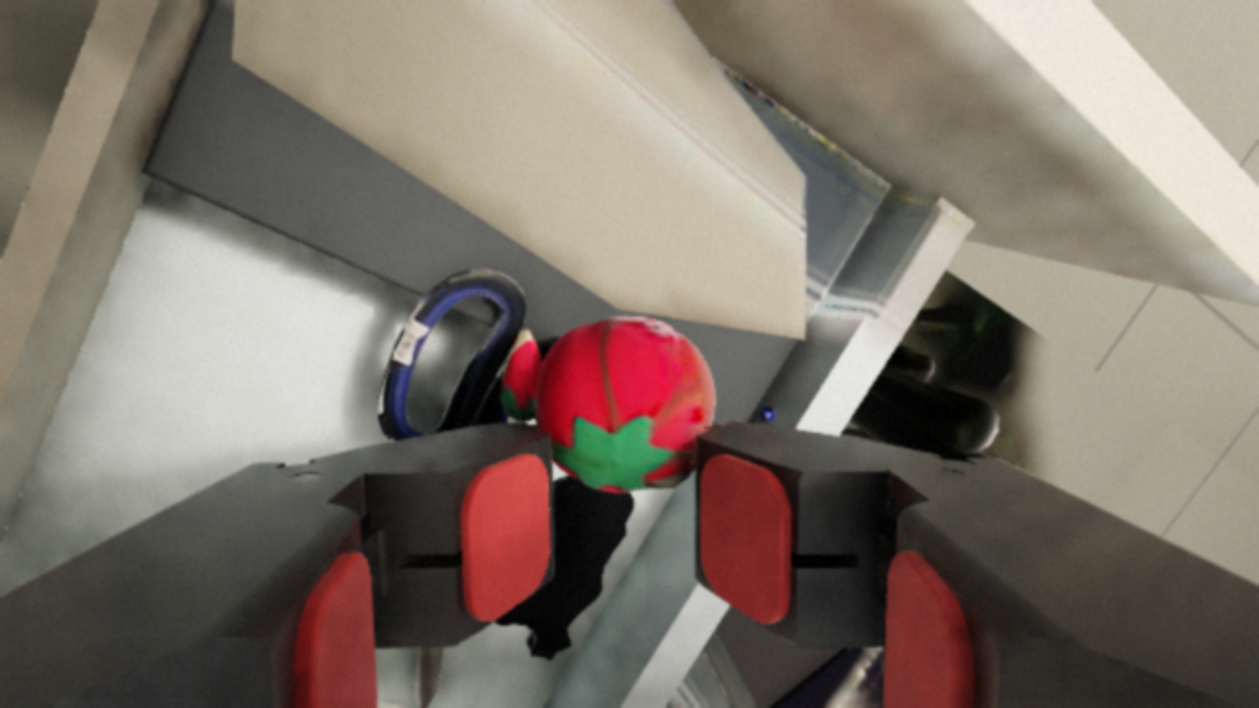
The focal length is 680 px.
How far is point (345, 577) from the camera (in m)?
0.098
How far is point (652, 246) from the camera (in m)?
0.163
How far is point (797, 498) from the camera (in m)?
0.139
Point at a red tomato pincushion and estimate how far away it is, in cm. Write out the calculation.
Position in the image: (614, 435)
Opposite edges: (567, 473), (680, 334)
Size in pixels = √((680 - 567)² + (473 - 334)²) = 179 px
Actual size ≈ 4.6 cm
Distance = focal length × actual size / size in pixels = 680 × 4.6 / 179 = 17.5 cm
